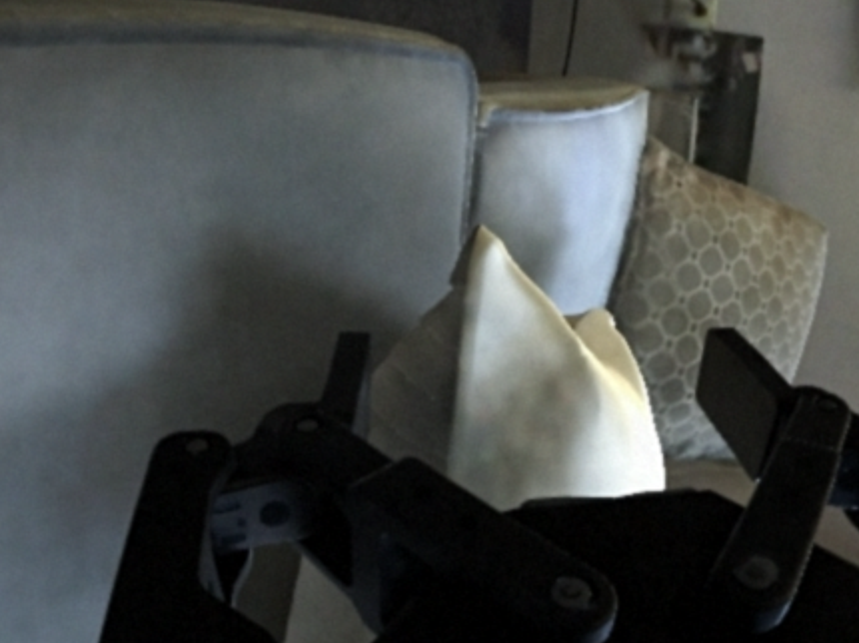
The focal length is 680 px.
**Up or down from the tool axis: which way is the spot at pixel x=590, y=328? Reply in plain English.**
In the gripper's frame, the vertical direction toward the spot at pixel x=590, y=328 is down.

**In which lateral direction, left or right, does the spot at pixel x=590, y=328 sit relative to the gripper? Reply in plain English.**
With respect to the fingers, the spot at pixel x=590, y=328 is located on the right.

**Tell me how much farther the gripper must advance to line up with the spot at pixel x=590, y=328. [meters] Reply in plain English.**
Along the tool axis, the spot at pixel x=590, y=328 sits beyond the tool tip by 0.264 meters.

